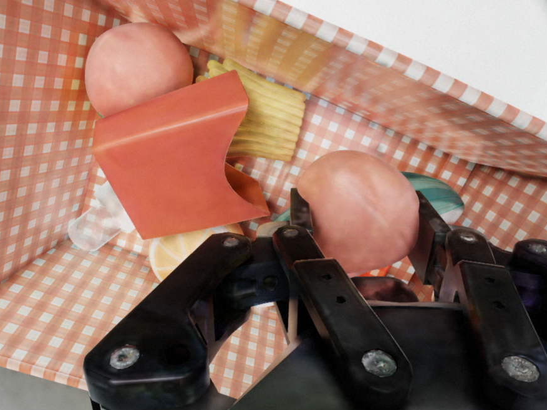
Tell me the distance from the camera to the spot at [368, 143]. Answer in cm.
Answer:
About 23.3 cm
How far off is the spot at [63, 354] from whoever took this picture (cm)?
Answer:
About 18.7 cm
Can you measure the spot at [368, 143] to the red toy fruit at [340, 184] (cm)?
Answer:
About 10.2 cm
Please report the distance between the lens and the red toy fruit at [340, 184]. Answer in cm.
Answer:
About 14.0 cm
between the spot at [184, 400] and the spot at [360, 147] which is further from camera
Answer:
The spot at [360, 147]
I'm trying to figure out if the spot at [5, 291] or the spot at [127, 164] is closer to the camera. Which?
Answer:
The spot at [127, 164]
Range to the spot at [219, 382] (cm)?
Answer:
About 20.4 cm
